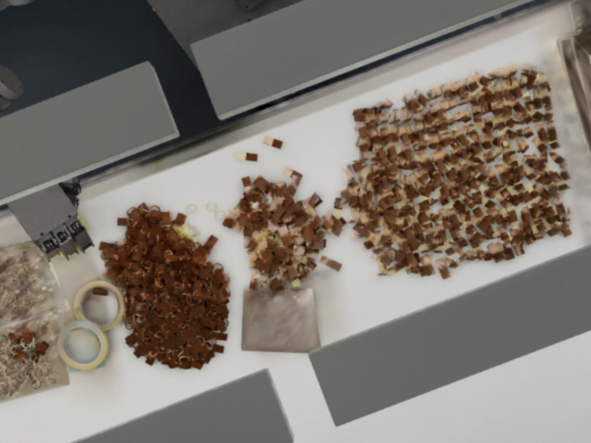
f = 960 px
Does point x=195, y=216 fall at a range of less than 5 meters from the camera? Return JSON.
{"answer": true}
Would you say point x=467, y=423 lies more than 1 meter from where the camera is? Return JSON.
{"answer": true}
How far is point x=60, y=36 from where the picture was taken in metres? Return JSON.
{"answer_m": 2.70}
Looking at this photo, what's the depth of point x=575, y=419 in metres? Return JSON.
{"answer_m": 1.88}
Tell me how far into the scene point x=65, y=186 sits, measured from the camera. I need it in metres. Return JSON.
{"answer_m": 1.79}
